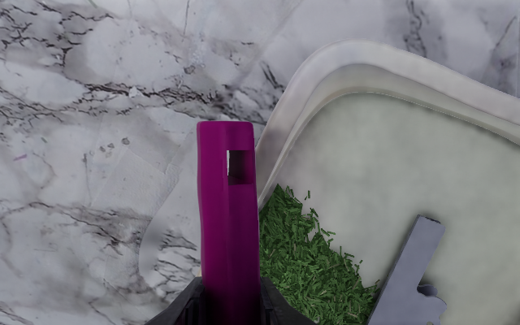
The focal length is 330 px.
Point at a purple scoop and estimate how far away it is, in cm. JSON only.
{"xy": [230, 240], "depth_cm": 11.1}
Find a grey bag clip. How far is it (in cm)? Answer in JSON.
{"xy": [401, 310], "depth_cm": 25.5}
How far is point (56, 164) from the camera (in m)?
0.25
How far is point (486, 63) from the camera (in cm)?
22.2
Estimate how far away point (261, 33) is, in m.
0.22
